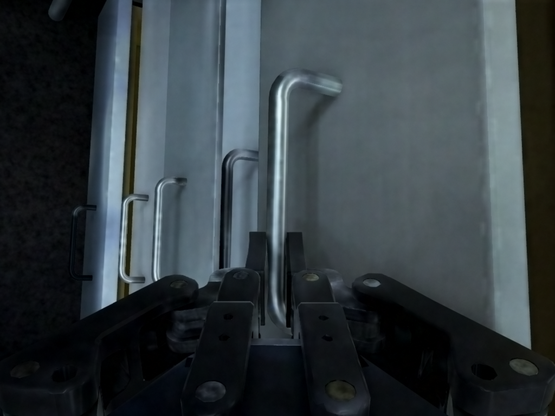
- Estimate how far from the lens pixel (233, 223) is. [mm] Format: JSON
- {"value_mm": 386}
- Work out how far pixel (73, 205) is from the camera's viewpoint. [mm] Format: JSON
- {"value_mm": 857}
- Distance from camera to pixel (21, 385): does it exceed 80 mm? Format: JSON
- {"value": true}
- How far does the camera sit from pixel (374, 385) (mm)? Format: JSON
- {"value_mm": 108}
